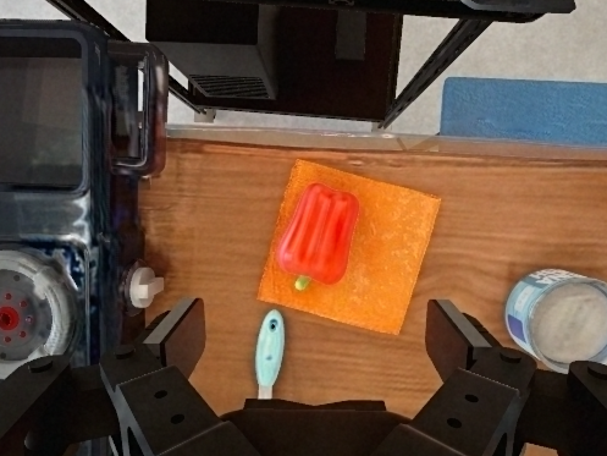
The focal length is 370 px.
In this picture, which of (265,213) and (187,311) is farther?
(265,213)

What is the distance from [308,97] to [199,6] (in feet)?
1.08

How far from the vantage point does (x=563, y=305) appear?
24.7 cm

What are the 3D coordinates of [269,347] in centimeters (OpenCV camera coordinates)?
(-2.5, 8.6, 26.8)

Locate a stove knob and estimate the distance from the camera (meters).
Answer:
[145, 283], 0.254 meters

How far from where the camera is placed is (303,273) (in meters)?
0.23

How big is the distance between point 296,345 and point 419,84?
1.477 feet

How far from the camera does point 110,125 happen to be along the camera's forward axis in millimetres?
235

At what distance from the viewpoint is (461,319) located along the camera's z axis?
0.12 m

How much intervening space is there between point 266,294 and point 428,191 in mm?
139

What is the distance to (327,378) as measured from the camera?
281mm

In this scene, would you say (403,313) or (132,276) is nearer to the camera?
(132,276)

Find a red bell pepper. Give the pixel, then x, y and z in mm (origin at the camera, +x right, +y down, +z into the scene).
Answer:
(313,226), at (6, -1, 229)

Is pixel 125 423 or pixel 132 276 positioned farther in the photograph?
pixel 132 276

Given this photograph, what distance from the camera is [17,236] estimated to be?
23.7 cm

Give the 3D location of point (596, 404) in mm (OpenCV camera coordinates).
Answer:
(63, 38, 81)

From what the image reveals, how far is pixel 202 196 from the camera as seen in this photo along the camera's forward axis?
0.897 feet

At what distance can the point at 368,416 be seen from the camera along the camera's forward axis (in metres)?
0.08

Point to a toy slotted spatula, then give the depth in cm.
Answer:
(270, 344), 26.9 cm

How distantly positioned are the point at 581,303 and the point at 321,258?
6.97 inches
